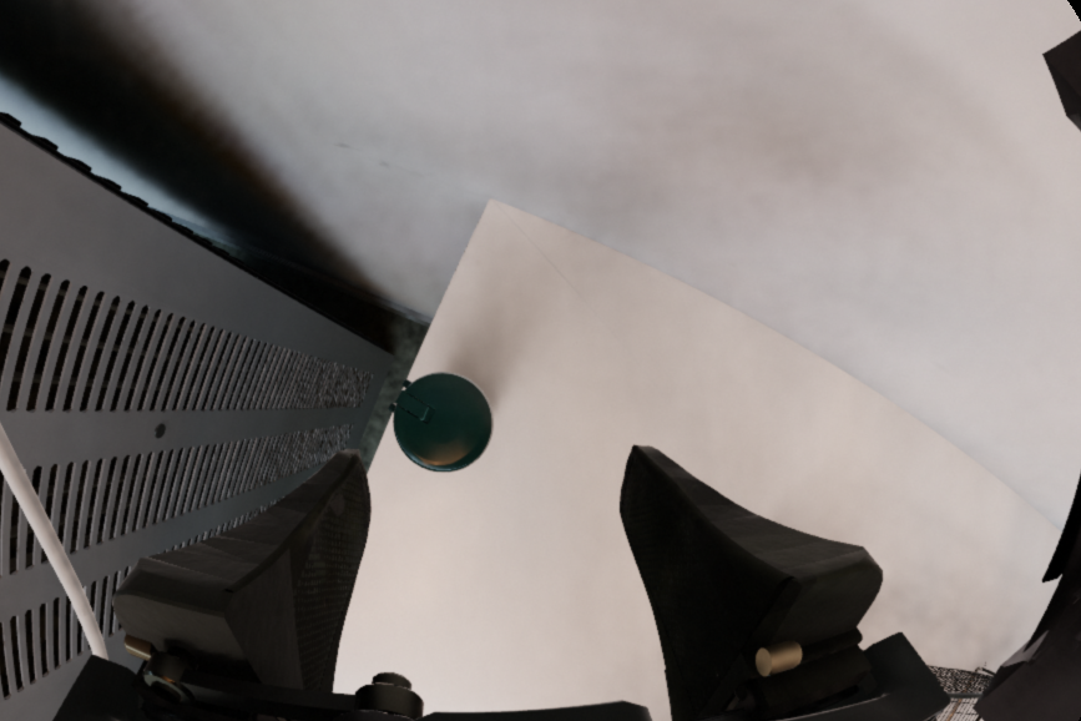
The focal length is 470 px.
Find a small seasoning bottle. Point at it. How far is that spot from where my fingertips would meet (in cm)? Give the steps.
Where the fingertips would meet: at (497, 479), depth ≈ 12.1 cm
Small seasoning bottle: at (451, 422), depth ≈ 16.3 cm
Ahead = object depth − fingertip depth = 16.3 − 12.1 = 4.2 cm
Right of the fingertips ≈ -1.6 cm
Down from the fingertips ≈ -1.0 cm
Straight-line distance = √(ahead² + right² + down²) = √(4.2² + (-1.6)² + (-1.0)²) = 4.6 cm
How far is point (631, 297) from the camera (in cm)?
27.2
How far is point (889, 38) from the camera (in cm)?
6.4
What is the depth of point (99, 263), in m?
0.180
